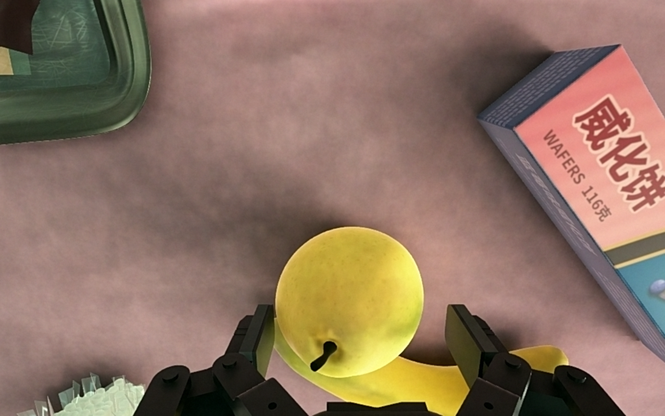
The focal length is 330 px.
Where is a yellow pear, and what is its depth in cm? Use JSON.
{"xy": [358, 290], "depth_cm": 13.7}
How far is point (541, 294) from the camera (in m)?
0.219
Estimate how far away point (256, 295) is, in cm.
21.4
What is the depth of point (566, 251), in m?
0.210
